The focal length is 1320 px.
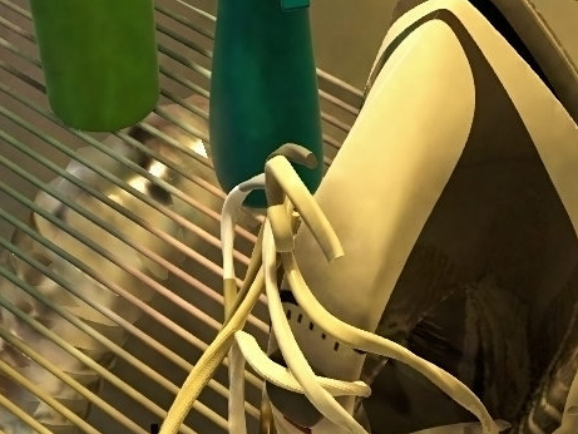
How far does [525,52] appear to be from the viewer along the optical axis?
1.369 feet

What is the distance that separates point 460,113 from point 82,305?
422 mm

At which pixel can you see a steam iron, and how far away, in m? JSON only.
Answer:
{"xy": [449, 330], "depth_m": 0.489}

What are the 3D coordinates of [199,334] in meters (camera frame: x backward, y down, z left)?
(-1.053, 0.093, 0.071)

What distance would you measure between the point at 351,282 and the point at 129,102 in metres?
0.32

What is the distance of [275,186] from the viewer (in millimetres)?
418

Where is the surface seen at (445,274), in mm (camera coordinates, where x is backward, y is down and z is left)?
(-440, 19, -52)

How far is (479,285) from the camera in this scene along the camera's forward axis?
453mm

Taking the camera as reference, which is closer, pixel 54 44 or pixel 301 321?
pixel 301 321

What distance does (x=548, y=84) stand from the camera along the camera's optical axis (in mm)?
426

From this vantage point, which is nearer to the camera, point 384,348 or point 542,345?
point 384,348

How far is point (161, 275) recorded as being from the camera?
0.79 metres

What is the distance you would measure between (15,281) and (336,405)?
0.911 feet

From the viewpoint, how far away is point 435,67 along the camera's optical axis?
39.7 centimetres

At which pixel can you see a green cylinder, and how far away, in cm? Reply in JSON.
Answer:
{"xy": [83, 49], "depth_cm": 67.1}

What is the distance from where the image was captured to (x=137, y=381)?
3.906ft

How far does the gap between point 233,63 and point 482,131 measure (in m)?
0.24

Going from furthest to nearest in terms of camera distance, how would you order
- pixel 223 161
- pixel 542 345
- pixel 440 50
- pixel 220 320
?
pixel 220 320 → pixel 223 161 → pixel 542 345 → pixel 440 50

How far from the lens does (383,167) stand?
403mm
